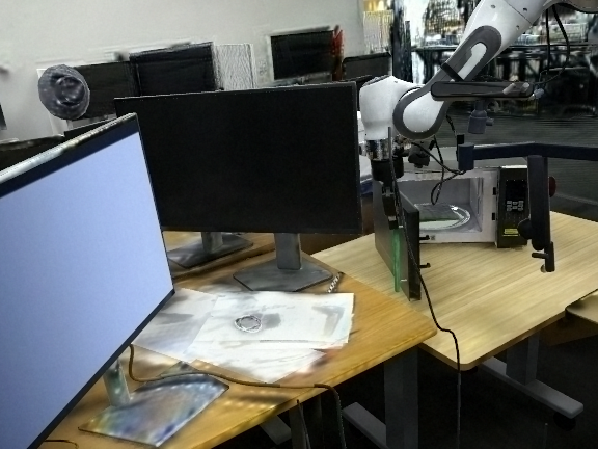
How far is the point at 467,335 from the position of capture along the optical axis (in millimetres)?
1283

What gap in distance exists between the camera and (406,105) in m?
1.133

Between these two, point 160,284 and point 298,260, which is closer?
point 160,284

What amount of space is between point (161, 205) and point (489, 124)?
81.4 centimetres

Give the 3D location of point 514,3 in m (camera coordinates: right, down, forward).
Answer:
(0.413, -0.425, 1.079)

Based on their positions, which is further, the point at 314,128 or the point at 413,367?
the point at 413,367

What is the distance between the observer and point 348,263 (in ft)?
5.534

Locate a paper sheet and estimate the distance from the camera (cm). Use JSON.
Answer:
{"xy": [324, 324], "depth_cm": 121.5}

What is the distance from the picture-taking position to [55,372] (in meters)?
0.788

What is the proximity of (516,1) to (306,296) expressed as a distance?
767mm

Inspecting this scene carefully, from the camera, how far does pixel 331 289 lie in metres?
1.368

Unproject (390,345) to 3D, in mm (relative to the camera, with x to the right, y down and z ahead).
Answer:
(187, 248, 1129)

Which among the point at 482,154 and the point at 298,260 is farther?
the point at 298,260

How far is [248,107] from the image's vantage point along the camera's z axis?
1.250 meters

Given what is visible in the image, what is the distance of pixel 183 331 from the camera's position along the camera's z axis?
1236 millimetres

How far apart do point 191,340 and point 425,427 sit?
110.9 centimetres

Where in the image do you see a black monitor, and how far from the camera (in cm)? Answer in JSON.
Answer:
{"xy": [228, 139], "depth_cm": 129.0}

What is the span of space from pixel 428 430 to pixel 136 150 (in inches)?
57.95

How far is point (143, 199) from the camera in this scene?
1.024 metres
